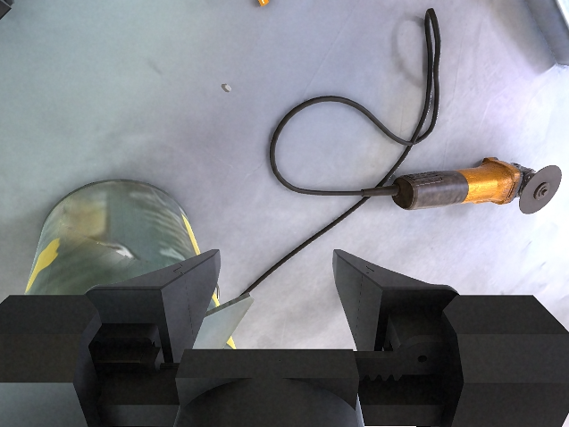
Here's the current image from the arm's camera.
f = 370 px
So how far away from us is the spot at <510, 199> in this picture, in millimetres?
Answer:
The spot at <510, 199> sits 599 mm from the camera.
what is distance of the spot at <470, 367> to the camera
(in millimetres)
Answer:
Looking through the camera, the spot at <470, 367> is about 103 mm away.
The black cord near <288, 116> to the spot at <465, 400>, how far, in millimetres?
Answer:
The 3D distance between the black cord near <288, 116> and the spot at <465, 400> comes to 378 mm.
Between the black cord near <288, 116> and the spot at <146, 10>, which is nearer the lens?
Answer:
In this photo, of the spot at <146, 10> and the black cord near <288, 116>, the one closer to the camera is the spot at <146, 10>.
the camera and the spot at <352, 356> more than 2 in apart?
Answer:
yes
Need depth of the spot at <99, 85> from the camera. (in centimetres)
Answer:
Looking through the camera, the spot at <99, 85> is about 35.4 cm away.
